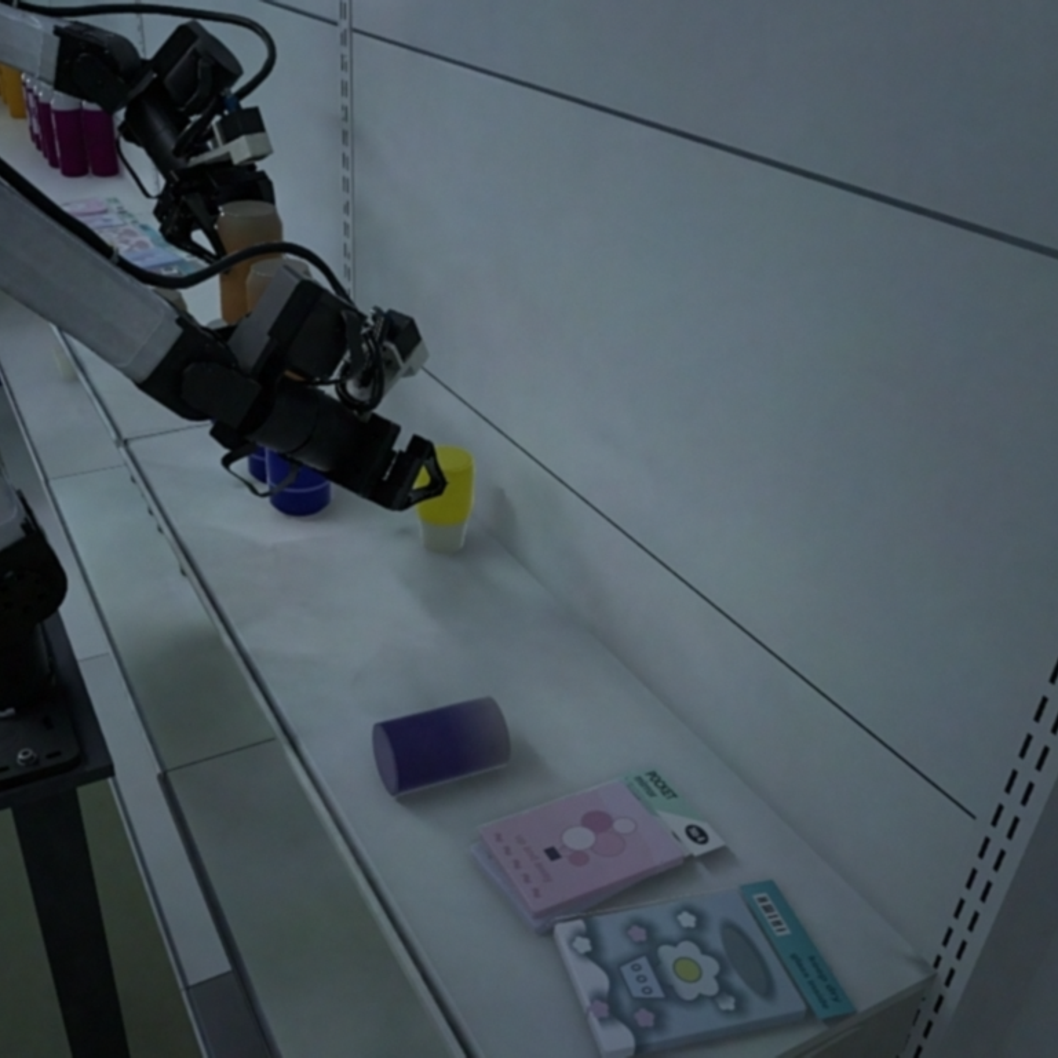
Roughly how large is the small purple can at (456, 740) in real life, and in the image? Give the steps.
Physical span ~ 9.6 cm
Edge pixels: (376, 761), (508, 728)
Span in the image = sqrt((508 - 376)**2 + (761 - 728)**2) = 136 px
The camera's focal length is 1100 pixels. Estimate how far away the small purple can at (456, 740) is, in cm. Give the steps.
Distance = focal length * physical span / span in the image = 1100 * 9.6 / 136 = 77.6 cm
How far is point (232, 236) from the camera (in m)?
1.05
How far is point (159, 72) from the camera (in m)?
1.08
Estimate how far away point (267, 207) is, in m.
1.07
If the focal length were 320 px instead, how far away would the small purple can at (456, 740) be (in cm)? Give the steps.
Distance = focal length * physical span / span in the image = 320 * 9.6 / 136 = 22.6 cm
